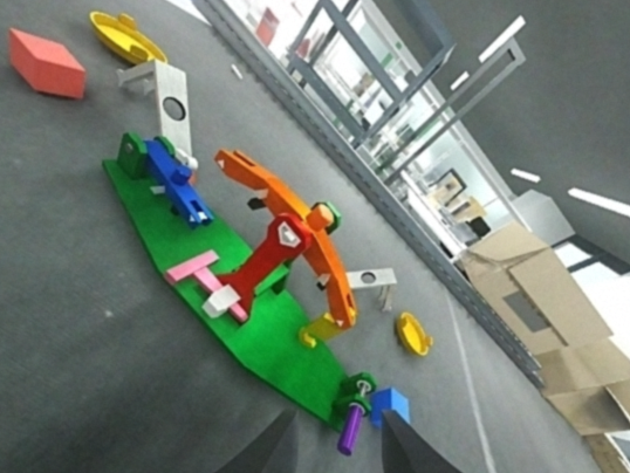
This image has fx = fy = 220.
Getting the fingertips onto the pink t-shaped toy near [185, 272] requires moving 0.135 m to the left, 0.069 m up and 0.091 m forward.
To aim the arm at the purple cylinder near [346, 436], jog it 0.005 m to the right and 0.083 m down.
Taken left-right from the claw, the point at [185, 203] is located 0.162 m to the left.
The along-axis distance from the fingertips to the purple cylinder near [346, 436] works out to 0.120 m.
